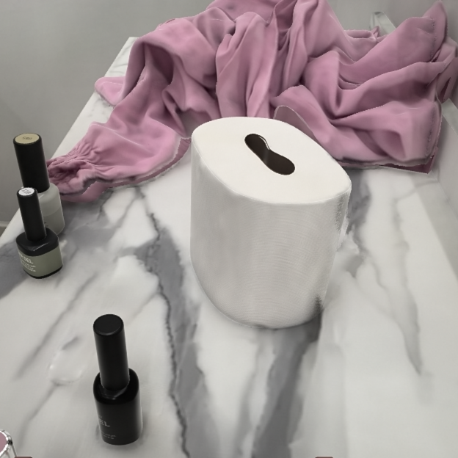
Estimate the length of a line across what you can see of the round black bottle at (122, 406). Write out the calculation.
True size: about 2.5 cm
Edge pixels: (96, 411), (140, 404)
Size in pixels = sqrt((140 - 96)^2 + (411 - 404)^2) = 45 px
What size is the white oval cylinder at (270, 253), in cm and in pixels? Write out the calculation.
True size: about 15.7 cm
Edge pixels: (269, 327), (272, 119)
Size in pixels = sqrt((272 - 269)^2 + (327 - 119)^2) = 208 px
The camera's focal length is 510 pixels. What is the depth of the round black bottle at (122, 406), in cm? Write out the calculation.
Distance from the camera = focal length * true size / size in pixels = 510 * 2.5 / 45 = 28.3 cm
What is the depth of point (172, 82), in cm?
60.0
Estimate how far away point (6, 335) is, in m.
0.367
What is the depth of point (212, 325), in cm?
37.7
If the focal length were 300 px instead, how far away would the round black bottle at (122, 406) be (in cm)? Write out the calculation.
Distance from the camera = focal length * true size / size in pixels = 300 * 2.5 / 45 = 16.7 cm
